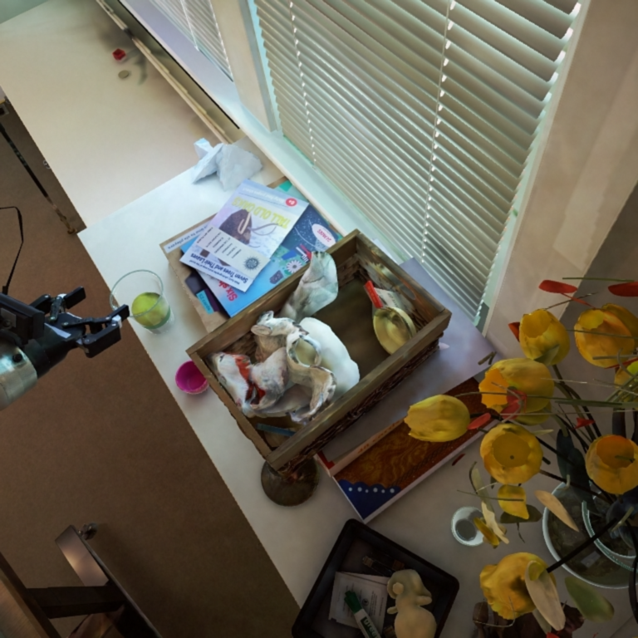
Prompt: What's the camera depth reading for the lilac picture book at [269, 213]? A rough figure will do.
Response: 40 inches

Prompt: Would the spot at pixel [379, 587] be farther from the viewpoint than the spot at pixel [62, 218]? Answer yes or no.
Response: no

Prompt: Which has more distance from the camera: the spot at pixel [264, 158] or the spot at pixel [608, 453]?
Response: the spot at pixel [264, 158]

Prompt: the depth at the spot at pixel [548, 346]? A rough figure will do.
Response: 17 inches

